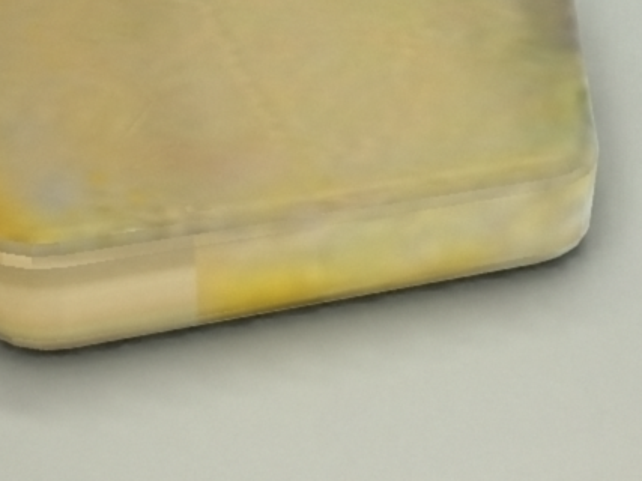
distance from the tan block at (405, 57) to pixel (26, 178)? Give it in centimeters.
Measured point to point, the tan block at (405, 57) and pixel (26, 178) are 3.8 cm apart.

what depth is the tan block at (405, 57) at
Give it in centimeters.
From the lens, the tan block at (405, 57) is about 16.3 cm away.

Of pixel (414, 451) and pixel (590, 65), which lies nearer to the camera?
Of pixel (414, 451) and pixel (590, 65), the lower depth value goes to pixel (414, 451).

